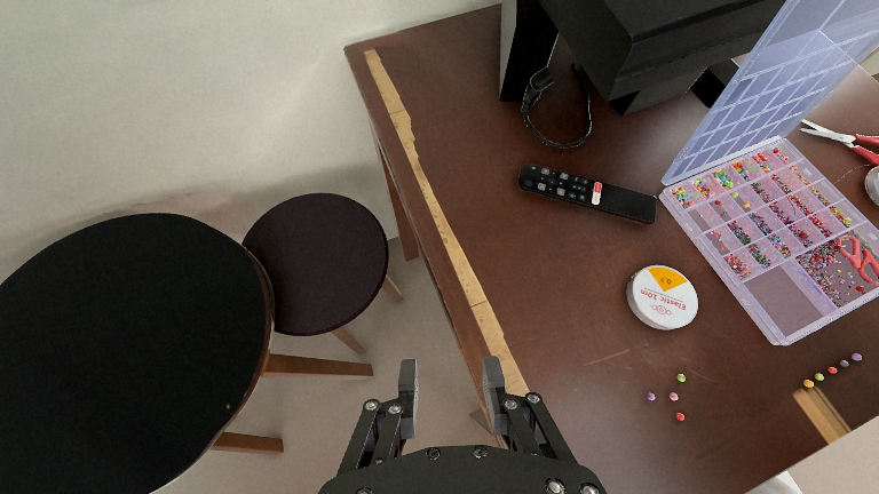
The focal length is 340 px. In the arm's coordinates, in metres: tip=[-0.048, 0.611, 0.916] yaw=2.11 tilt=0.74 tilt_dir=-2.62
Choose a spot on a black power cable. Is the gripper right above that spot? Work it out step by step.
Black power cable: pixel (530, 97)
Spot straight below the gripper: (438, 383)
Offset right in the picture ≈ 0.119 m
Offset up in the picture ≈ 0.312 m
Picture right, in the arm's axes = (cos(yaw), sin(yaw)) = (cos(2.11), sin(2.11)) = (-0.513, 0.858)
Picture up, in the arm's axes = (-sin(yaw), cos(yaw)) = (-0.858, -0.513)
Move = offset right × picture right + offset up × picture up = 0.119 × (-0.513, 0.858) + 0.312 × (-0.858, -0.513) = (-0.329, -0.058) m
New position = tip + move = (-0.048, 0.611) + (-0.329, -0.058) = (-0.377, 0.553) m
Length of the move = √((-0.329)² + (-0.058)²) = 0.334 m
Lined up (within 0.02 m)? 0.334 ≥ 0.02, so no
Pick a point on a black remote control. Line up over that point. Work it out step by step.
Black remote control: pixel (647, 207)
Spot straight below the gripper: (438, 383)
Offset right in the picture ≈ 0.244 m
Offset up in the picture ≈ 0.176 m
Picture right, in the arm's axes = (cos(yaw), sin(yaw)) = (cos(2.11), sin(2.11)) = (-0.513, 0.858)
Picture up, in the arm's axes = (-sin(yaw), cos(yaw)) = (-0.858, -0.513)
Move = offset right × picture right + offset up × picture up = 0.244 × (-0.513, 0.858) + 0.176 × (-0.858, -0.513) = (-0.276, 0.119) m
New position = tip + move = (-0.048, 0.611) + (-0.276, 0.119) = (-0.324, 0.730) m
Length of the move = √((-0.276)² + 0.119²) = 0.301 m
Lined up before the move (within 0.02 m)? 0.301 ≥ 0.02, so no
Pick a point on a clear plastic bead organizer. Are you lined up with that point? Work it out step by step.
Clear plastic bead organizer: pixel (829, 39)
Spot straight below the gripper: (438, 383)
Offset right in the picture ≈ 0.352 m
Offset up in the picture ≈ 0.265 m
Picture right, in the arm's axes = (cos(yaw), sin(yaw)) = (cos(2.11), sin(2.11)) = (-0.513, 0.858)
Picture up, in the arm's axes = (-sin(yaw), cos(yaw)) = (-0.858, -0.513)
Move = offset right × picture right + offset up × picture up = 0.352 × (-0.513, 0.858) + 0.265 × (-0.858, -0.513) = (-0.408, 0.166) m
New position = tip + move = (-0.048, 0.611) + (-0.408, 0.166) = (-0.456, 0.777) m
Length of the move = √((-0.408)² + 0.166²) = 0.440 m
Lined up (within 0.02 m)? 0.440 ≥ 0.02, so no
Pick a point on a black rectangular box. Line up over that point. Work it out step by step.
Black rectangular box: pixel (520, 37)
Spot straight below the gripper: (438, 383)
Offset right in the picture ≈ 0.100 m
Offset up in the picture ≈ 0.353 m
Picture right, in the arm's axes = (cos(yaw), sin(yaw)) = (cos(2.11), sin(2.11)) = (-0.513, 0.858)
Picture up, in the arm's axes = (-sin(yaw), cos(yaw)) = (-0.858, -0.513)
Move = offset right × picture right + offset up × picture up = 0.100 × (-0.513, 0.858) + 0.353 × (-0.858, -0.513) = (-0.354, -0.095) m
New position = tip + move = (-0.048, 0.611) + (-0.354, -0.095) = (-0.402, 0.516) m
Length of the move = √((-0.354)² + (-0.095)²) = 0.367 m
Lined up before the move (within 0.02 m)? 0.367 ≥ 0.02, so no
